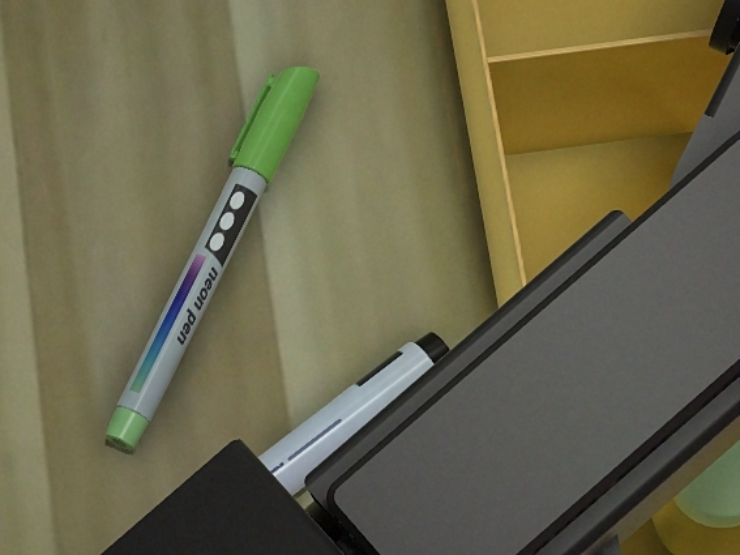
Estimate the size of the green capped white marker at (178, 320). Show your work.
Physical span ≈ 10.0 cm
Edge pixels: (117, 446), (252, 171)
Apparent span = √((252 - 117)² + (446 - 171)²) = 306 px
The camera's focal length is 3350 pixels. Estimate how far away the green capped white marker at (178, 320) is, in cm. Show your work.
Distance from the camera = focal length · physical span / apparent span = 3350 · 10.0 / 306 = 109.5 cm
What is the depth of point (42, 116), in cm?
109.3
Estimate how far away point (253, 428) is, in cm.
105.7
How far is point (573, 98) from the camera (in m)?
1.050
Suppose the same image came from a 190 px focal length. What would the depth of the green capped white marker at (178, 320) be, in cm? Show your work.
Distance from the camera = focal length · physical span / apparent span = 190 · 10.0 / 306 = 6.2 cm
